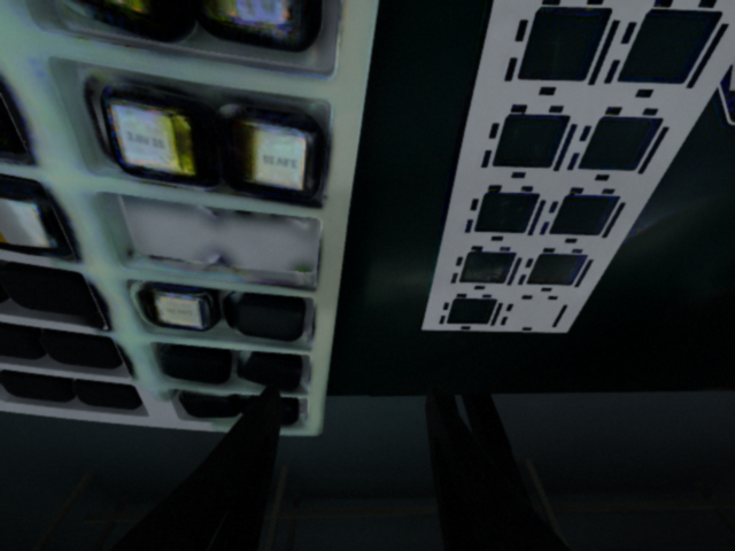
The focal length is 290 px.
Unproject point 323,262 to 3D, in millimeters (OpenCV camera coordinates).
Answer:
(-26, -8, 172)

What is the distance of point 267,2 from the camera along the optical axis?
0.105 metres

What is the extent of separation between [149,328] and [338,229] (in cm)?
16.1

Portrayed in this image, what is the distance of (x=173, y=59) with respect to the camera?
0.116m

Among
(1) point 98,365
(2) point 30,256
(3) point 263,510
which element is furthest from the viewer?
(1) point 98,365

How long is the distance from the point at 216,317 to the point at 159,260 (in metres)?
0.051

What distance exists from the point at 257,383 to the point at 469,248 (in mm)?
197

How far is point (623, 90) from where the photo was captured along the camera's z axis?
0.451 feet

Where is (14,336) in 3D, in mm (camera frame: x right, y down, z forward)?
(-252, 44, 206)

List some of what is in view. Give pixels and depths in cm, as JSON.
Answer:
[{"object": "open black casing", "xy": [203, 310], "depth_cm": 19.1}, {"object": "white sheet", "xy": [686, 111], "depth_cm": 14.3}]

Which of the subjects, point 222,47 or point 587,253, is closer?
point 222,47

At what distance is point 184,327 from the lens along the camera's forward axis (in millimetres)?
200

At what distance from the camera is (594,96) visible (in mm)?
139

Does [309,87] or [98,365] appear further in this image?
[98,365]

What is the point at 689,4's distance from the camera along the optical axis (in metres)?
0.120

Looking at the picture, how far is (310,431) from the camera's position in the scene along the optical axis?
0.933ft

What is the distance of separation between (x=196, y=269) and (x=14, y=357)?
7.46 inches

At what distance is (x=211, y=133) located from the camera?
0.429 feet
